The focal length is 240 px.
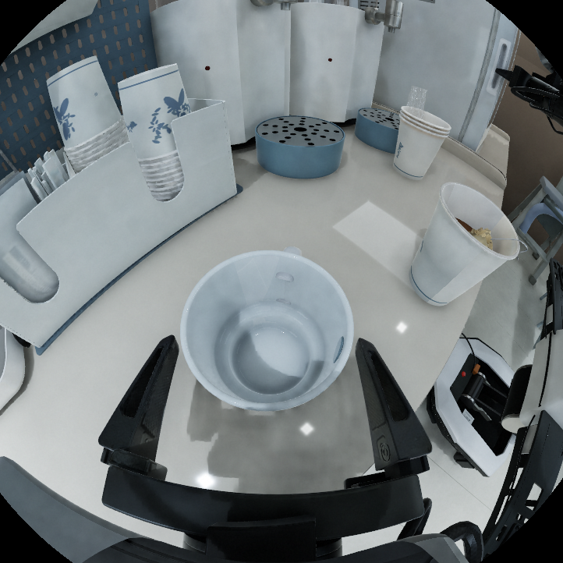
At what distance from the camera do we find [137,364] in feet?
0.502

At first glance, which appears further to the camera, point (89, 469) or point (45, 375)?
point (45, 375)

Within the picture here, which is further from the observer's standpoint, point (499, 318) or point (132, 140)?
point (499, 318)

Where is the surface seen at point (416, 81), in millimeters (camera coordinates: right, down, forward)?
(309, -448, 347)

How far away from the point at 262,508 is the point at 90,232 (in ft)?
0.670

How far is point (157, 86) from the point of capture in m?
0.121

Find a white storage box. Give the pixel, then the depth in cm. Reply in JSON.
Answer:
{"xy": [107, 210], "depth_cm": 14.9}

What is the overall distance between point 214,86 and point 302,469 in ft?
1.248

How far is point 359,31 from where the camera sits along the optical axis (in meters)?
0.214

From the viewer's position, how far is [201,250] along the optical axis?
0.212m

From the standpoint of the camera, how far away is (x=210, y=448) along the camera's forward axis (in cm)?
12.5

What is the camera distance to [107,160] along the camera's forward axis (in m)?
0.125

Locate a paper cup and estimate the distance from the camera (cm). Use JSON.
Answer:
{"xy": [476, 242], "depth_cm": 11.0}

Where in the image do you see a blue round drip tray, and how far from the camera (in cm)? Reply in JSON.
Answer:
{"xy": [281, 154], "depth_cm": 24.9}

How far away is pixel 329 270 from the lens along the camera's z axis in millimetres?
201

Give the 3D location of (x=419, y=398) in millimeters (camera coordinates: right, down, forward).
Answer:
(102, 85, 142)

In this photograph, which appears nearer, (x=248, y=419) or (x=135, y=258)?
(x=248, y=419)

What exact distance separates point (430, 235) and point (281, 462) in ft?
0.613

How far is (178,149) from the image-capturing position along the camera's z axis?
16.5cm

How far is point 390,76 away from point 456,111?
0.179m

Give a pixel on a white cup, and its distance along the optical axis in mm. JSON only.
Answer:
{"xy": [254, 331], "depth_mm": 164}
